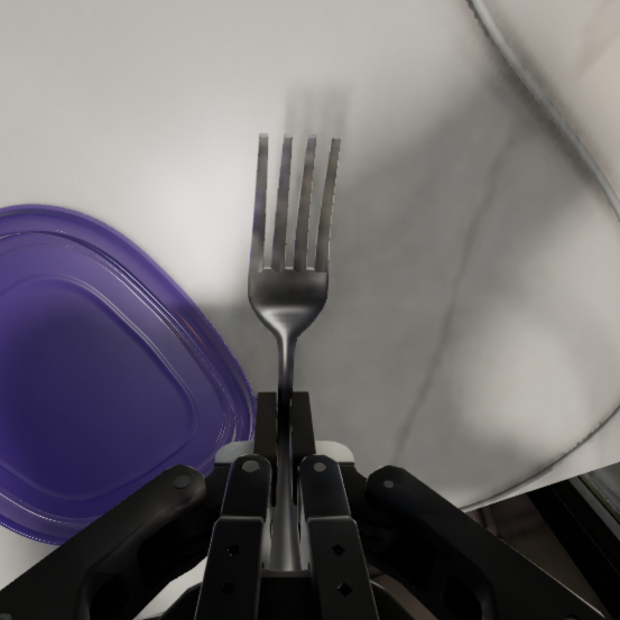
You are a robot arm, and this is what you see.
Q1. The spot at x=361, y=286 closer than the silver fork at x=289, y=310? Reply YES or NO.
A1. NO.

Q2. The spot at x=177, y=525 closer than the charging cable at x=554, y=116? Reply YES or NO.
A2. YES.

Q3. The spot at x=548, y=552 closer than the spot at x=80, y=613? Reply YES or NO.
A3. NO.

